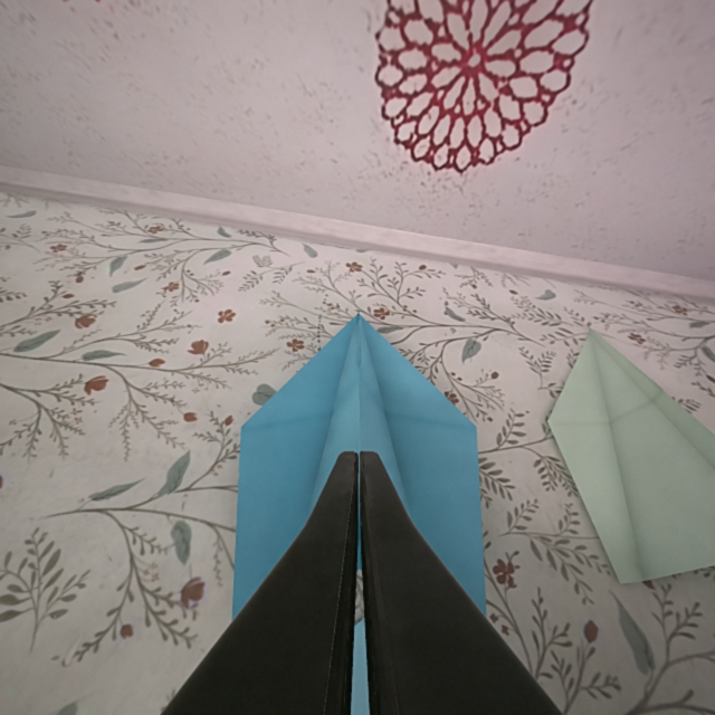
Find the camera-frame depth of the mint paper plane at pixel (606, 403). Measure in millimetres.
242 millimetres
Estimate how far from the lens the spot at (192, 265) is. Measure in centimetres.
31.0 centimetres
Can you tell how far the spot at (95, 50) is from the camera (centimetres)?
28.5 centimetres
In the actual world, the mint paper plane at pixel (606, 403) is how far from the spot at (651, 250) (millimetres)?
248 millimetres
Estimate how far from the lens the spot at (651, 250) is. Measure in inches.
13.8 inches
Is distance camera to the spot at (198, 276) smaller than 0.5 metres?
Yes
